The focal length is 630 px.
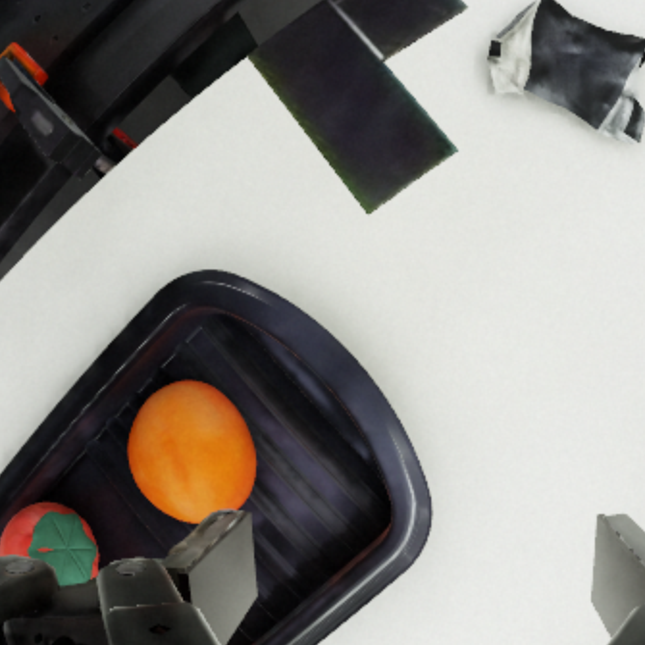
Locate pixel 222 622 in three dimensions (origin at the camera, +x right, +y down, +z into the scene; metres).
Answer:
(-0.021, 0.057, 0.111)

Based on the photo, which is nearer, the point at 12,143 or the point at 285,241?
the point at 285,241

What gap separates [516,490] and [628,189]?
143mm

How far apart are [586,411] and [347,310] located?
113 millimetres

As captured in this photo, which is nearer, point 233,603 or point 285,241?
point 233,603

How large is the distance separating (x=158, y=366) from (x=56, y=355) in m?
0.063

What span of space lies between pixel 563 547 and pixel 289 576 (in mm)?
122

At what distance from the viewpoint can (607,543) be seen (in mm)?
111

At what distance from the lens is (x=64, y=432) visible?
265 mm

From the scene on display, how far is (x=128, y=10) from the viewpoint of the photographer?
1.055ft

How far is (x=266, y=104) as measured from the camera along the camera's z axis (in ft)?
0.956

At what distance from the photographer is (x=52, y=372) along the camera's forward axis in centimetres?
30.4

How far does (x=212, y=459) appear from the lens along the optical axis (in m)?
0.241

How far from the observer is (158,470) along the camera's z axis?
0.242 metres

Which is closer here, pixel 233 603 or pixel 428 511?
pixel 233 603

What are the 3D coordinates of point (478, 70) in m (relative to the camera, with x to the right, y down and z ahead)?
(0.070, -0.119, 0.272)

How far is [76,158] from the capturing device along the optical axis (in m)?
0.286
